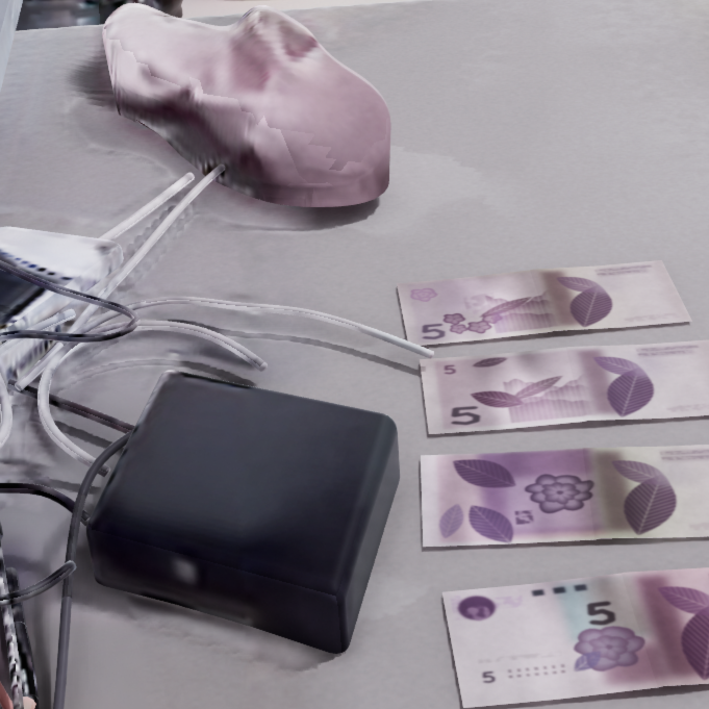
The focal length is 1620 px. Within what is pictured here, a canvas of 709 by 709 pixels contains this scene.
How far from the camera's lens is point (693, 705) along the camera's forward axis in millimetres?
559

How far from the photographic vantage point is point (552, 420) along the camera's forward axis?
0.71m

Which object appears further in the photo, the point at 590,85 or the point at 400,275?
the point at 590,85

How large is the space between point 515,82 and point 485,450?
41.8 cm

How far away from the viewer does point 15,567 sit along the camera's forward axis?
0.65m

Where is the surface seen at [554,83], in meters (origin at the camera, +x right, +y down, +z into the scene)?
(0.129, -0.174, 1.047)

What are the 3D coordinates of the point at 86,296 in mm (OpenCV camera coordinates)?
(-118, -26, 714)

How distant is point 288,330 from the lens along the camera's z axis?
0.80 metres

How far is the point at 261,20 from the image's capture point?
38.12 inches

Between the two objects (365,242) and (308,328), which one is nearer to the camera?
(308,328)

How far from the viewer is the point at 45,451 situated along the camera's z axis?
2.356 feet

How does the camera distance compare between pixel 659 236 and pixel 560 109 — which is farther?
pixel 560 109

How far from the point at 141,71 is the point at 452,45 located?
0.25 metres

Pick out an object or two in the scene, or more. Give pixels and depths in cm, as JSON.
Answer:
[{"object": "small pink cloth", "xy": [301, 104], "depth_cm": 88.8}, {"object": "black box", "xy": [241, 467], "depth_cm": 64.4}]

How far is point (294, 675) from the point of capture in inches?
22.98

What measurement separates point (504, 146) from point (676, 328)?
232 millimetres

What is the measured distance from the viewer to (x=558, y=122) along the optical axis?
3.262 ft

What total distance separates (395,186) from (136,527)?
36.6 cm
